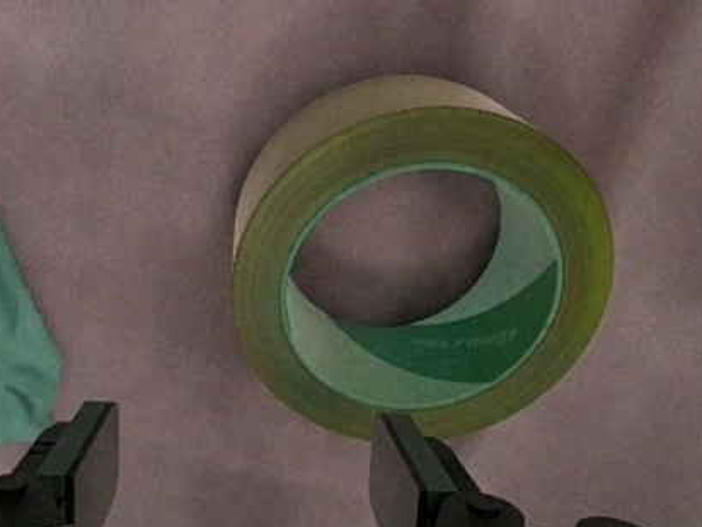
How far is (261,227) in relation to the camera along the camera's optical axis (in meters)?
0.18

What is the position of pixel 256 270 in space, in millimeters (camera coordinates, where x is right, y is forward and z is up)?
(-28, 188, -2)

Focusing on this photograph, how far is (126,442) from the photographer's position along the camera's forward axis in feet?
0.87

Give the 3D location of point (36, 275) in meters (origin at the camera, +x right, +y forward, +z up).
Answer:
(-0.116, 0.229, -0.004)

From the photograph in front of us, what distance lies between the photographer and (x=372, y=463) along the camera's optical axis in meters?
0.15

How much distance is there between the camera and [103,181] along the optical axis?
0.22 meters

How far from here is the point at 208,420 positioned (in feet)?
0.87

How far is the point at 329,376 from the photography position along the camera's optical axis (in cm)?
21.1

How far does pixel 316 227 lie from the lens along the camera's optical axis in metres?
0.24

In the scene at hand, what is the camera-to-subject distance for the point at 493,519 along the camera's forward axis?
107mm

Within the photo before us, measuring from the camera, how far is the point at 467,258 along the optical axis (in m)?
0.25

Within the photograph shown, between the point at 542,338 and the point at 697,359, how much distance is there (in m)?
0.10

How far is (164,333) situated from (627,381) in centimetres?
18.0

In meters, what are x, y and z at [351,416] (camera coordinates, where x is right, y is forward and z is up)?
(-0.002, 0.215, -0.048)

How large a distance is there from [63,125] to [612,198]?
185 millimetres
